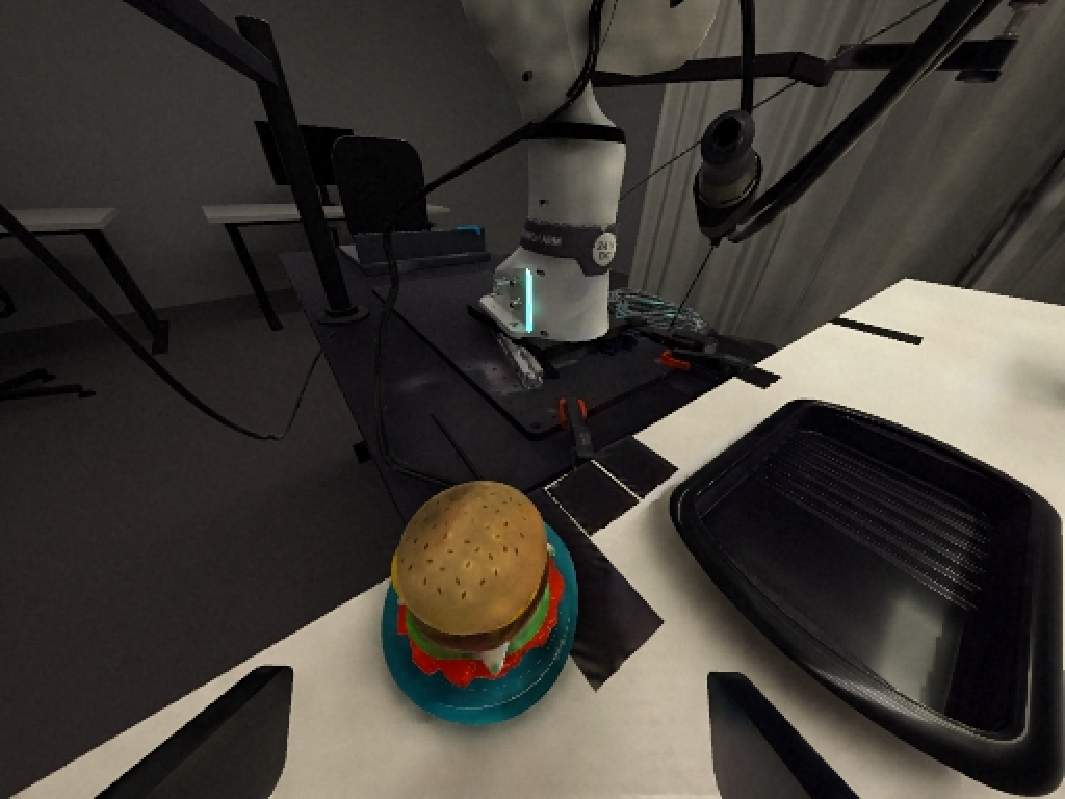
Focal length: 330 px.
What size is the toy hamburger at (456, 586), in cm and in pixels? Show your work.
Actual size ≈ 6.6 cm
Edges: (399, 603), (553, 559)
Size in pixels = √((553 - 399)² + (603 - 559)²) = 160 px
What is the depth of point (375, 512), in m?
1.109
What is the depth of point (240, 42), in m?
0.323
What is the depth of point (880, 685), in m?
0.128
